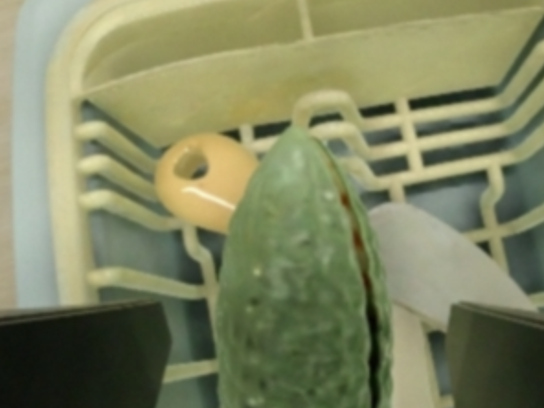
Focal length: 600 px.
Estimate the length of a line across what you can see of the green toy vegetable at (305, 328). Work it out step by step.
Actual size ≈ 4.0 cm
Edge pixels: (215, 328), (393, 328)
Size in the image = 393 - 215 = 178 px
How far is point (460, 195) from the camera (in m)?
0.206
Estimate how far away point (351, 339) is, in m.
0.121
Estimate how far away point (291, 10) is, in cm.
15.6
